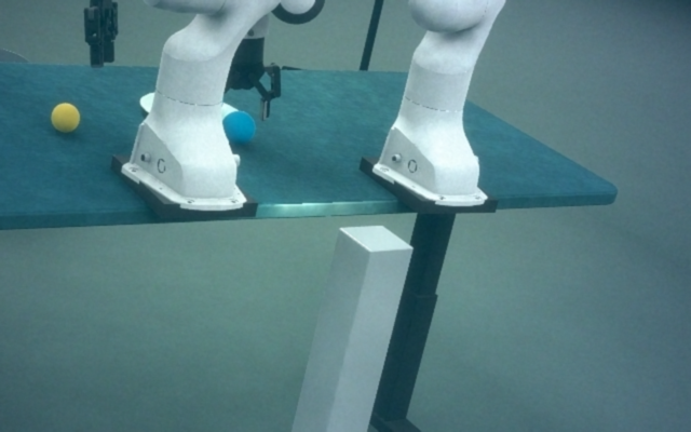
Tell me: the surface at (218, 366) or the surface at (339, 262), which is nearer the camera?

surface at (339, 262)

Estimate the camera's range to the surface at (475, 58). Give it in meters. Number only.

2.86

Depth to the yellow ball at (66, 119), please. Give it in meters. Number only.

2.78

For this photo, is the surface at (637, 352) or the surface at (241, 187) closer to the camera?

surface at (241, 187)

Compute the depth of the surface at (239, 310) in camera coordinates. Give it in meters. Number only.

4.01

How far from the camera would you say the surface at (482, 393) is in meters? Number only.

3.87

